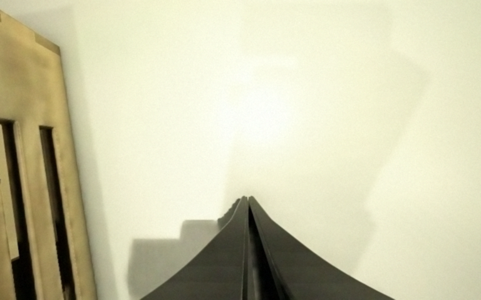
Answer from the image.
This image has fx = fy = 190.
To bring the tool in line with the spot at (x=468, y=152), nudge it right.
The spot at (x=415, y=102) is located 5.5 inches from the end effector's fingertips.
The spot at (x=458, y=60) lies roughly 7.3 inches from the fingertips.
The approach-axis offset between the TCP and the spot at (x=468, y=152) is 1.4 inches.
